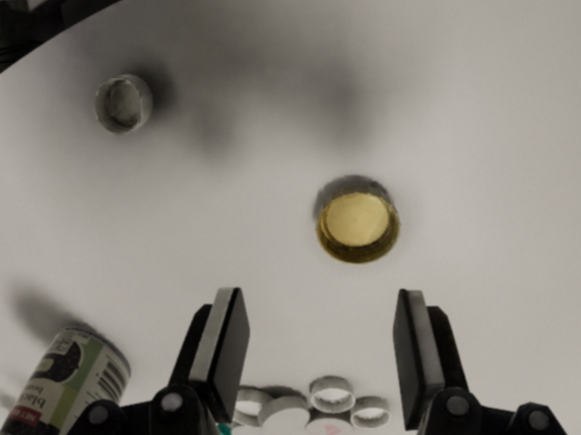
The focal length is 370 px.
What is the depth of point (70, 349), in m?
0.21
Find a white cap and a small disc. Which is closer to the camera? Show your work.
White cap: pixel (381, 411), depth ~ 28.2 cm
Small disc: pixel (356, 208), depth ~ 17.9 cm
Depths: 17.9 < 28.2
Closer: small disc
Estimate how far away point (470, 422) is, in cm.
6.9
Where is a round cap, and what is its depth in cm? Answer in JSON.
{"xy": [124, 102], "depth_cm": 14.5}
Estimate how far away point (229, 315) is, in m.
0.10
